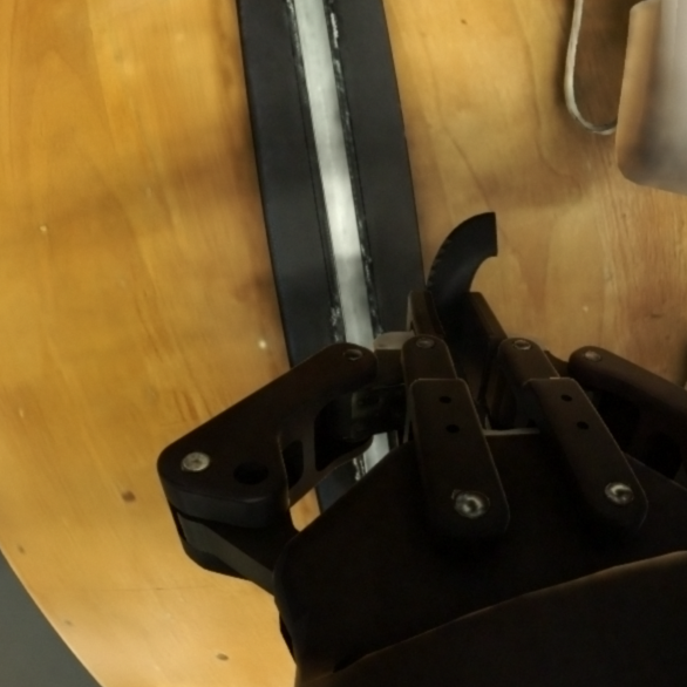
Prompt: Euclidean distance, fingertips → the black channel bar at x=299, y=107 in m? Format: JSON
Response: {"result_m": 0.113}

